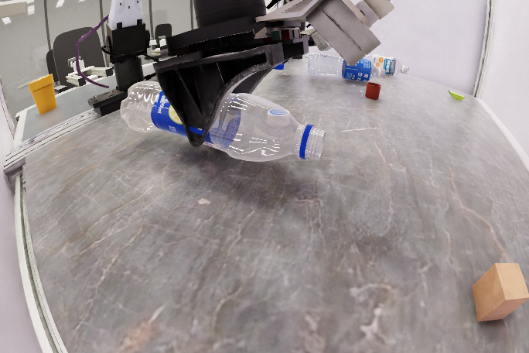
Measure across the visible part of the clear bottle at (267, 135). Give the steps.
Real size ≈ 5.1 cm
Edges: (256, 161), (281, 106)
Size in the image = √((281 - 256)² + (161 - 106)²) = 60 px
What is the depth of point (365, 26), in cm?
10.7
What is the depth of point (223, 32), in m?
0.14
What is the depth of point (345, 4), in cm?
10.5
